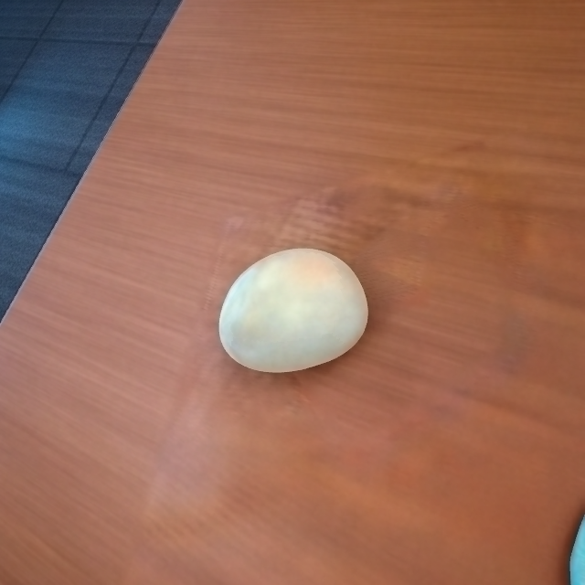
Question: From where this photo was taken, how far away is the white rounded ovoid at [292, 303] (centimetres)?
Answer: 13.4 centimeters.

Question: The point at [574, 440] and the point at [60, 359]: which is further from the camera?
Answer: The point at [60, 359].

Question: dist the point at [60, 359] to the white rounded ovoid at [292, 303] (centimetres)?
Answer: 13.1 centimeters.

